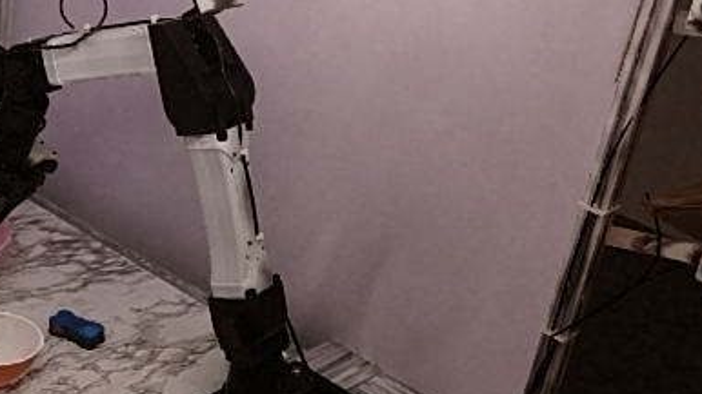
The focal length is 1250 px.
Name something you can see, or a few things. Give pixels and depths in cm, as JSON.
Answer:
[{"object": "bowl", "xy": [13, 345], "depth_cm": 148.6}, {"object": "whiteboard eraser", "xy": [77, 325], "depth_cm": 156.3}]

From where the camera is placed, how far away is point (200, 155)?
1.390 metres

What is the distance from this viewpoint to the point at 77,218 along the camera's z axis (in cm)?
195.9

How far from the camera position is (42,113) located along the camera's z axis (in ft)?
5.037

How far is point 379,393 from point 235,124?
420mm

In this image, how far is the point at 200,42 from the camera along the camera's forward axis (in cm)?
142.7

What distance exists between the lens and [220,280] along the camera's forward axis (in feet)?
4.679

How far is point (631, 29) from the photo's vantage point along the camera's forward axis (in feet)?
4.340

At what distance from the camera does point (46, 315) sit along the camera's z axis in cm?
160.8

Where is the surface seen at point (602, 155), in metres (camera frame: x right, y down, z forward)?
(0.265, -0.043, 1.365)

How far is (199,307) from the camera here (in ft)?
5.578

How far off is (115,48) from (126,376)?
40.2 centimetres

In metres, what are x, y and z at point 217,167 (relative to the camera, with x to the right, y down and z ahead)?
(-0.148, -0.033, 1.389)
